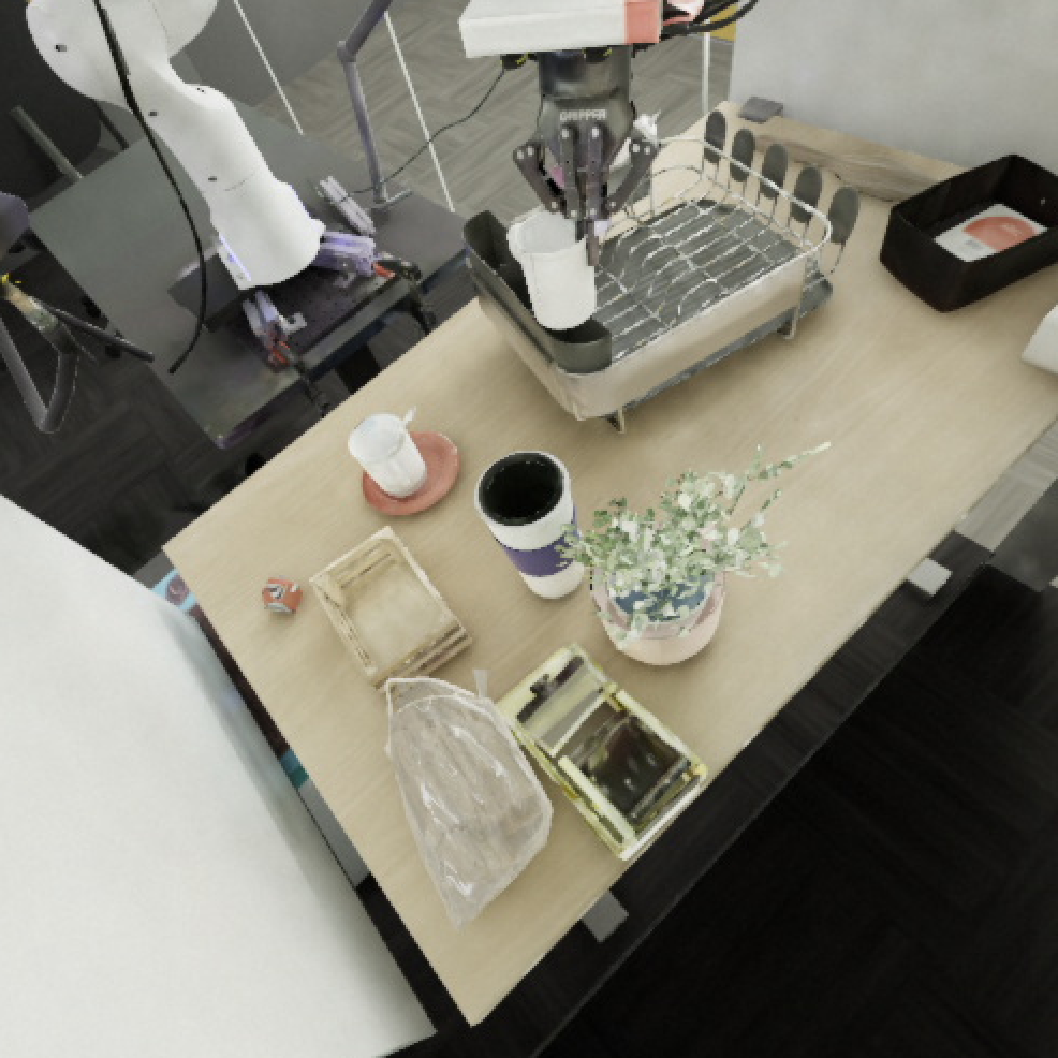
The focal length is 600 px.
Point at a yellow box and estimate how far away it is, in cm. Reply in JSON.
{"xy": [625, 775], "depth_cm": 47.3}
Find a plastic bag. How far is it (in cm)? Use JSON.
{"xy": [473, 790], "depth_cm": 50.5}
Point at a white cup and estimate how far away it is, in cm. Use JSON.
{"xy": [569, 284], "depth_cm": 57.8}
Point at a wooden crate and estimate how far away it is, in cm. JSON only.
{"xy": [402, 644], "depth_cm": 68.7}
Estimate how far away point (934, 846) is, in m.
1.147
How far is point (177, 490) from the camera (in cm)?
204.4
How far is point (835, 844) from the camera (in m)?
1.183
